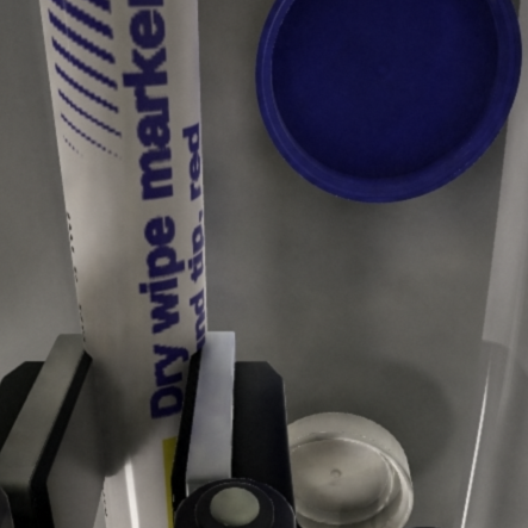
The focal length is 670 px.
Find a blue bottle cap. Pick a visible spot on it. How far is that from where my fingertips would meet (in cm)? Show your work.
Where the fingertips would meet: at (153, 381), depth ≈ 10.9 cm
Blue bottle cap: at (380, 50), depth ≈ 11.0 cm
Ahead = object depth − fingertip depth = 11.0 − 10.9 = 0.1 cm
Right of the fingertips ≈ 3.7 cm
Down from the fingertips ≈ -5.4 cm
Total distance = √(ahead² + right² + down²) = √(0.1² + 3.7² + (-5.4)²) = 6.5 cm
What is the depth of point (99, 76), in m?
0.07
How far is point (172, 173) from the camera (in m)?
0.08
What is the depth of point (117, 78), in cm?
7.5
